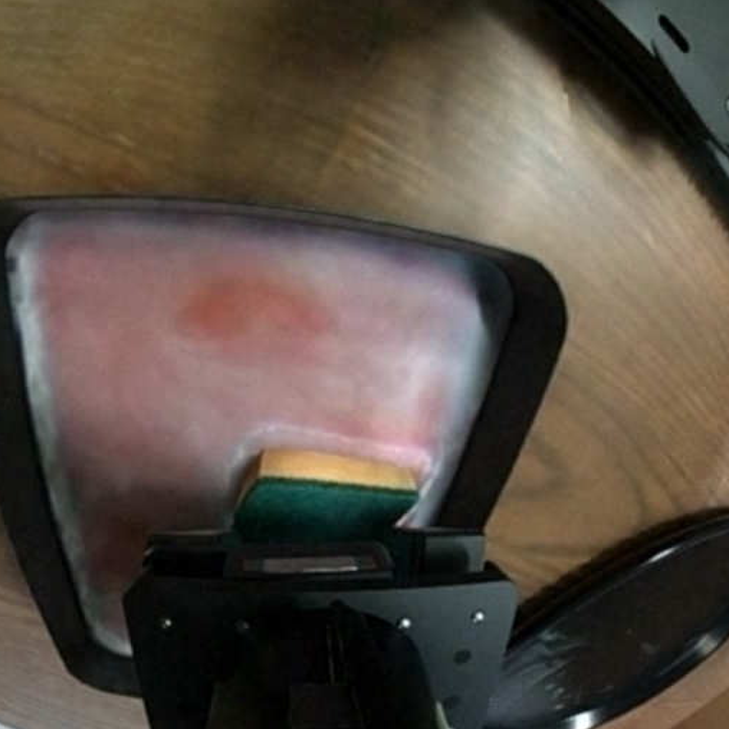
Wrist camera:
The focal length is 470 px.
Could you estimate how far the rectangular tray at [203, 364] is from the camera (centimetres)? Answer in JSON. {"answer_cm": 15.7}
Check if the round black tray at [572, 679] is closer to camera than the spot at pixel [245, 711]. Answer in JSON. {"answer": false}
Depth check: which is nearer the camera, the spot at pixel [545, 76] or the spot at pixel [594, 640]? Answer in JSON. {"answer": "spot at pixel [545, 76]"}
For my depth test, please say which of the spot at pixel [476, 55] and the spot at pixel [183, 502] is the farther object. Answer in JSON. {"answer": "spot at pixel [183, 502]"}
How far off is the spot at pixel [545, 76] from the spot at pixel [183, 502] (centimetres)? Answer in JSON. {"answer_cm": 22.3}
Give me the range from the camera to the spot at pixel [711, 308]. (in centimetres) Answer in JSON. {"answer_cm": 19.2}
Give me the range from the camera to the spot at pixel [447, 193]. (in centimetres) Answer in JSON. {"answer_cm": 15.7}
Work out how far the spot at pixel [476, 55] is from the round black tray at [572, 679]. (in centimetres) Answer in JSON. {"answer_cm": 47.1}
